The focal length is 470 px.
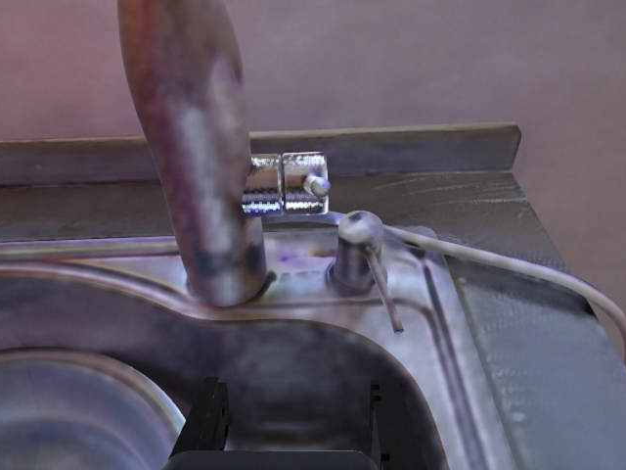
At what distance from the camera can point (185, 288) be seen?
344 millimetres

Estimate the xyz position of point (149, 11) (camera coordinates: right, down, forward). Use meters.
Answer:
(-0.069, -0.094, 0.201)

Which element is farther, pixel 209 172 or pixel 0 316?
pixel 0 316

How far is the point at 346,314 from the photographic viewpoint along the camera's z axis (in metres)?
0.33

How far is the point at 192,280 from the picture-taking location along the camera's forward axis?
322 mm

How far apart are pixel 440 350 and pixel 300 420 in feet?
0.54

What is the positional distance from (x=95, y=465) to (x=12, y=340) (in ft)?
0.42

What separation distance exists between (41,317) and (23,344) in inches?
1.75

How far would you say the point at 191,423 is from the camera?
11.1cm

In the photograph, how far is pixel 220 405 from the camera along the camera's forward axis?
0.385 feet

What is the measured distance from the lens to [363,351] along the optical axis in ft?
1.04

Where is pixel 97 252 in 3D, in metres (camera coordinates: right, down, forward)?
(-0.167, 0.013, 0.371)

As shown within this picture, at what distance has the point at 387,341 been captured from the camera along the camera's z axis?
30.9 centimetres

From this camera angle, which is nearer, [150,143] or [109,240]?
[150,143]

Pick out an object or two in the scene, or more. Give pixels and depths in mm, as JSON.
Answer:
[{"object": "shiny metal cylinder", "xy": [312, 170], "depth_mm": 278}, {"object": "thin whitish tube", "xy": [615, 315], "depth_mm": 318}, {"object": "metal tap", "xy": [206, 69], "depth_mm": 218}, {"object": "small domed metal cylinder", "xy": [353, 235], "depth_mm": 303}]

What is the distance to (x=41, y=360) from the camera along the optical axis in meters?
0.41

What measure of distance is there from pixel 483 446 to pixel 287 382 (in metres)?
0.16

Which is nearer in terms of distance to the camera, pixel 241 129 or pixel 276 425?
pixel 241 129
